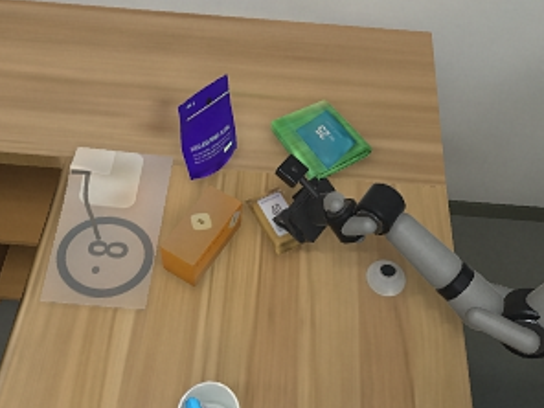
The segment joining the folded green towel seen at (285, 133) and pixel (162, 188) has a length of 0.27 m.
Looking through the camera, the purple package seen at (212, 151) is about 1.36 m away.
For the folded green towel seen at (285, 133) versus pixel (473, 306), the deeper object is the folded green towel seen at (285, 133).
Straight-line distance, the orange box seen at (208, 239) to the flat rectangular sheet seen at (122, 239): 0.18 m.
